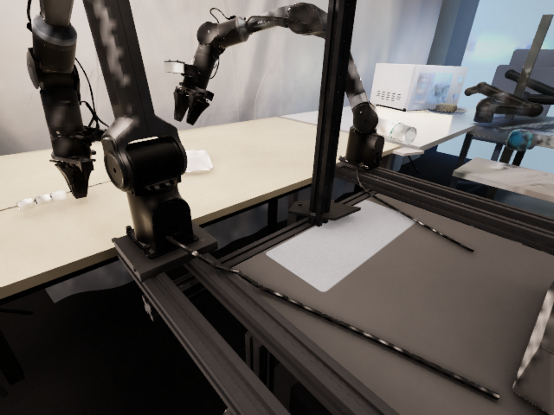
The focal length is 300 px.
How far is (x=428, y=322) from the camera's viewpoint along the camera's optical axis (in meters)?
0.390

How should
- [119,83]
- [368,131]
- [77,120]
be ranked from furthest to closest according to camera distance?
1. [368,131]
2. [77,120]
3. [119,83]

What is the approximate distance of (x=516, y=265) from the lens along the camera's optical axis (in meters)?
0.504

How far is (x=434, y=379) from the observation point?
321 mm

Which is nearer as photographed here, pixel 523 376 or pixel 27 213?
pixel 523 376

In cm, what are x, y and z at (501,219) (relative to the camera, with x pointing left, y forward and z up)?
(-45.5, 60.1, -2.4)

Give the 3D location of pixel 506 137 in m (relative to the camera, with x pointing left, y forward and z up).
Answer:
(-1.128, 1.457, 0.346)

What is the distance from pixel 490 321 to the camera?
396mm

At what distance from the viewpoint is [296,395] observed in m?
0.504

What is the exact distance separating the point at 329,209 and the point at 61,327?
128.9cm

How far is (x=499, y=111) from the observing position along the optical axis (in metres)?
1.492

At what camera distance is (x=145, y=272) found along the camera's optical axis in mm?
406

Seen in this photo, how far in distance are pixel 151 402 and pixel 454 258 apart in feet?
3.368

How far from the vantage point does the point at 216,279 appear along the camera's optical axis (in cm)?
41.5

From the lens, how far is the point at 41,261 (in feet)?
1.470

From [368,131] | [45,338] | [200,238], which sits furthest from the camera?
[45,338]

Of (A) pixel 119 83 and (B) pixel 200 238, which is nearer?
(A) pixel 119 83

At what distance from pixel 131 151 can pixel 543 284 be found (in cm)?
63.9

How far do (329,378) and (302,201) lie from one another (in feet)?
1.301

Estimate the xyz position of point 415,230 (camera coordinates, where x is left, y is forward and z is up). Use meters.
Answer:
(-0.280, 0.599, -0.046)

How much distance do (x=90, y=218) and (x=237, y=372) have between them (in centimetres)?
44.0

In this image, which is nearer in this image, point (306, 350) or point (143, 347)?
point (306, 350)

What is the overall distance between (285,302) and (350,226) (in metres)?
0.254
